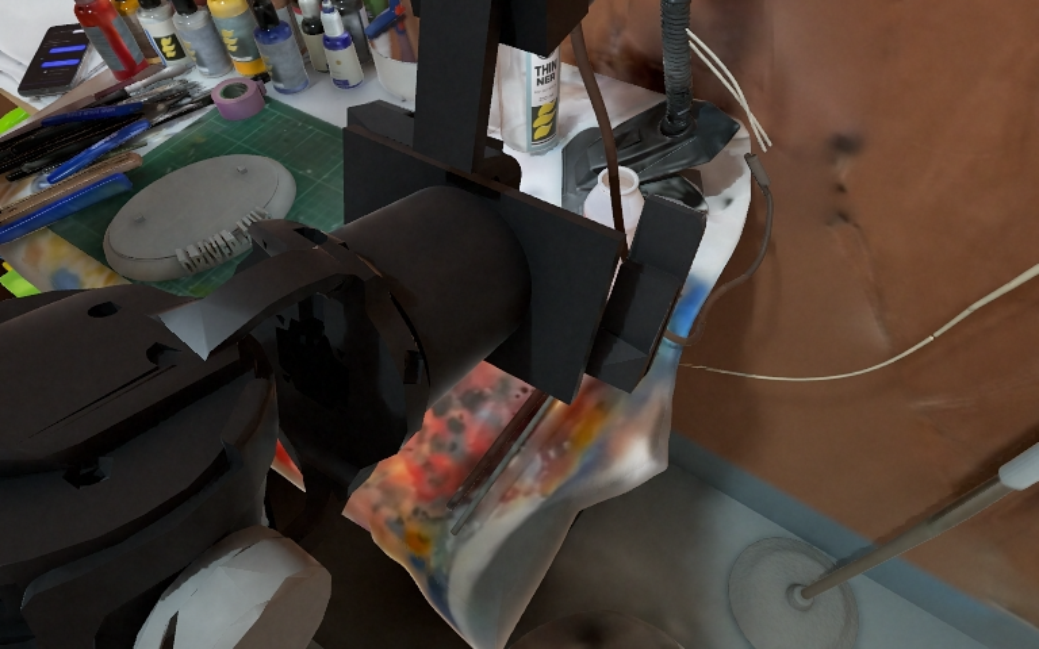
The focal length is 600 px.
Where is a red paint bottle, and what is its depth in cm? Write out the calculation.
Position in the image: (106, 33)
Opposite edges: (94, 47), (127, 25)
Size in pixels = √((127 - 94)² + (47 - 25)²) = 40 px
Actual size ≈ 3.7 cm
Depth = focal length · actual size / size in pixels = 600 · 3.7 / 40 = 55.5 cm
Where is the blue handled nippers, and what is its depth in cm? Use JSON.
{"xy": [83, 160], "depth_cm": 51.8}
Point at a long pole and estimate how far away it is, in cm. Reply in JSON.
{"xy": [778, 572], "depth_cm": 94.9}
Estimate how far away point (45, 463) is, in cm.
8.3
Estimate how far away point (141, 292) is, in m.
0.11
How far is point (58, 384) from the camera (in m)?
0.09
